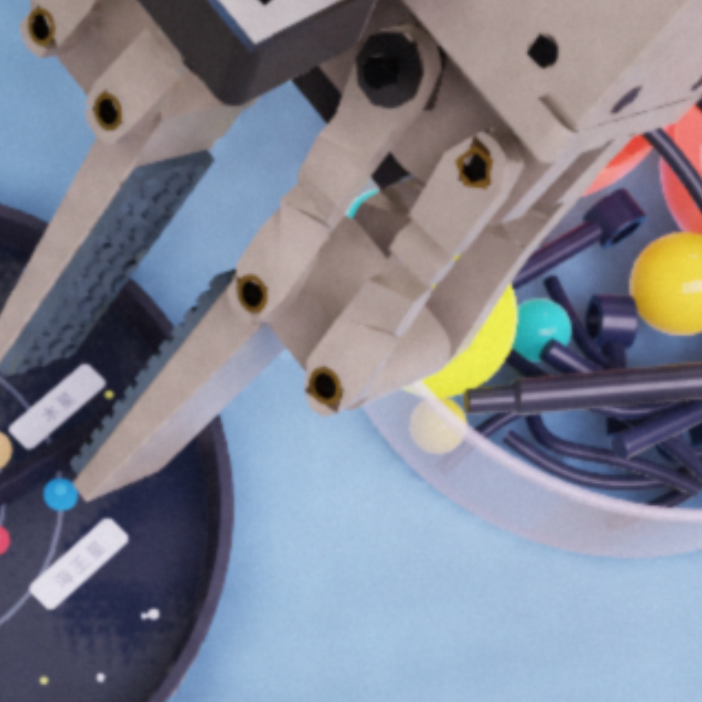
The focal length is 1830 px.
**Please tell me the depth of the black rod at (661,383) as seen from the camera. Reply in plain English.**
The distance between the lens and the black rod at (661,383) is 358 mm.

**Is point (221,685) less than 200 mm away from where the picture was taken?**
no

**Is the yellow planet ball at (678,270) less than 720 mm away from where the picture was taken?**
yes

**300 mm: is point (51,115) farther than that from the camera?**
yes

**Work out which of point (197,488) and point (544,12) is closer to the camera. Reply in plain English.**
In this photo, of point (197,488) and point (544,12), the one closer to the camera is point (544,12).

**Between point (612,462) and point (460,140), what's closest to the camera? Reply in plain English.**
Looking at point (612,462) and point (460,140), what sits nearer the lens is point (460,140).

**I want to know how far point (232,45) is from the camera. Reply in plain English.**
Relative to the camera, point (232,45) sits at a depth of 227 mm.

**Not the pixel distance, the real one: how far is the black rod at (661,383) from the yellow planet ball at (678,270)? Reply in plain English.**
A straight line from the black rod at (661,383) to the yellow planet ball at (678,270) would be 24 mm long.

